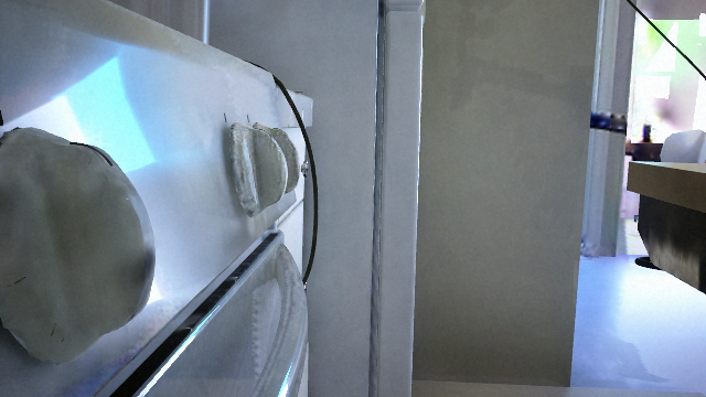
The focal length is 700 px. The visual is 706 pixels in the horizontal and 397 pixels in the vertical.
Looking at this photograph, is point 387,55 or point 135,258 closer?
point 135,258

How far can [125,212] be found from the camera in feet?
0.548

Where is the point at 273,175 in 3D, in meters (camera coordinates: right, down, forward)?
(-0.048, -0.014, 0.421)

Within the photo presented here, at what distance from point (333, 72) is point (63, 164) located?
128.3 centimetres

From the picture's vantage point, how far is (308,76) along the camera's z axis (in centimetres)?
142.7

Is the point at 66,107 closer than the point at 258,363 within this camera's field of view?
Yes

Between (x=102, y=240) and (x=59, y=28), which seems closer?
(x=102, y=240)

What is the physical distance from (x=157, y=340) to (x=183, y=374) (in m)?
0.020

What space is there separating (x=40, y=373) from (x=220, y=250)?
187 millimetres

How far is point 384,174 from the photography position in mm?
1444

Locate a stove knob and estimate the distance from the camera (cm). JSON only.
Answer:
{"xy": [248, 163], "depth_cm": 41.0}

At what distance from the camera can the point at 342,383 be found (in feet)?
4.891

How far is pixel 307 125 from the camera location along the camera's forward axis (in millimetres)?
1332

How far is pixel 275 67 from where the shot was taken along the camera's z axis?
1427 mm

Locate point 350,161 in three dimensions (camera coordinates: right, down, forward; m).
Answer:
(-0.006, -0.076, 1.441)

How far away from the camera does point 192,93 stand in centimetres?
35.9

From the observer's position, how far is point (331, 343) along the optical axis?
148.3cm

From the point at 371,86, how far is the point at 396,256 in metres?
0.352
